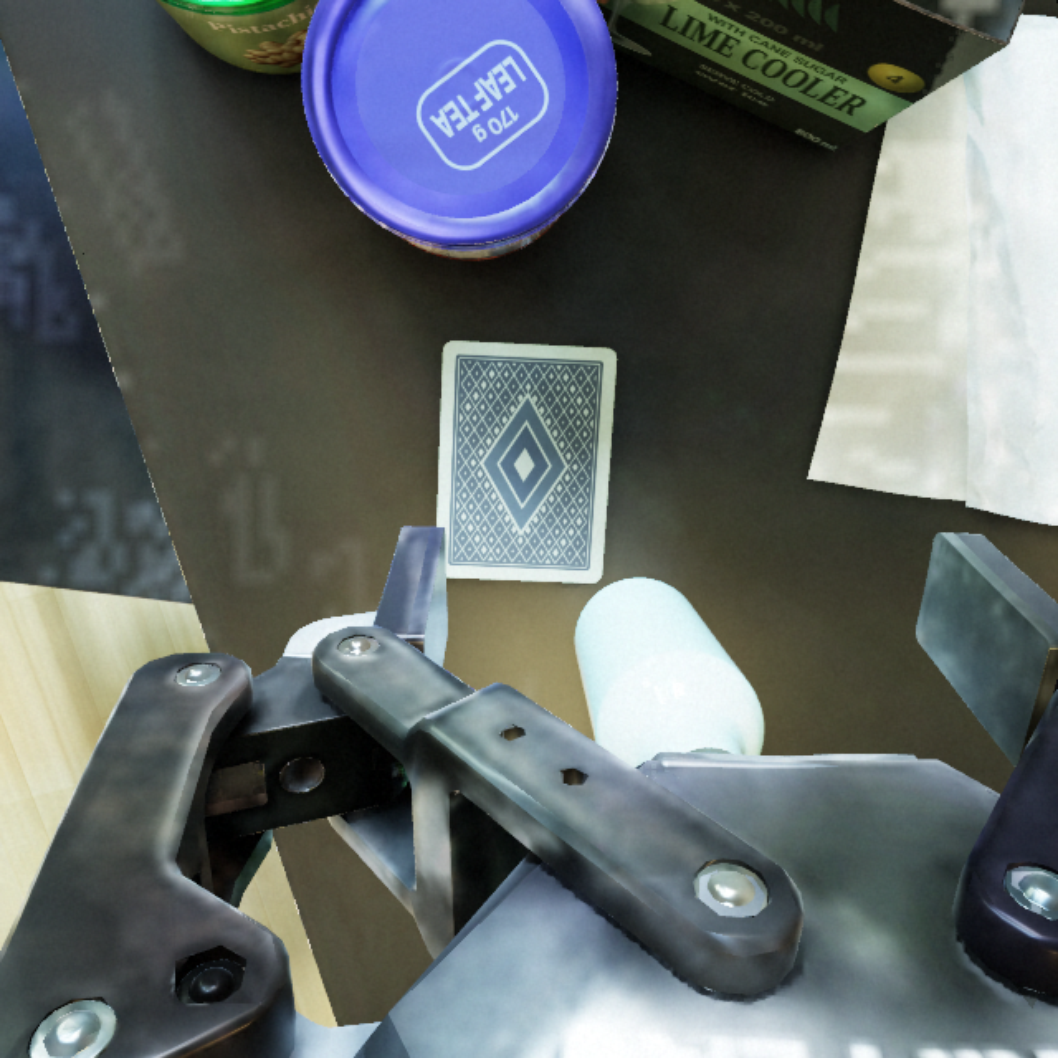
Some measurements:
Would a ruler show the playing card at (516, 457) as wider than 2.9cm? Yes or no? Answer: Yes.
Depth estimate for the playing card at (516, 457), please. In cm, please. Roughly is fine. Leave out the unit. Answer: 34
